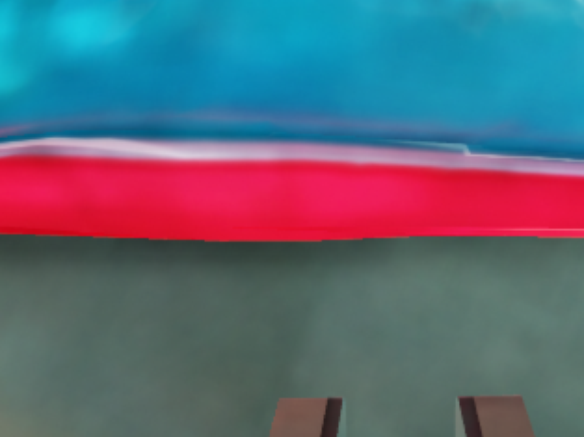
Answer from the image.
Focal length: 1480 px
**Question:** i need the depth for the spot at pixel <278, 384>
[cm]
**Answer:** 20.1

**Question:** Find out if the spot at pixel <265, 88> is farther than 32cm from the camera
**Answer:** no

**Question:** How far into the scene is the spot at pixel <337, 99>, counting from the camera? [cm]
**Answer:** 16.3

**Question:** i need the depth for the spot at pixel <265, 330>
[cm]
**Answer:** 20.0

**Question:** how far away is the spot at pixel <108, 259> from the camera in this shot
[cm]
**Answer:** 19.3

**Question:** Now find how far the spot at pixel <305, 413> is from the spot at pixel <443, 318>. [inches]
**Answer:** 2.4

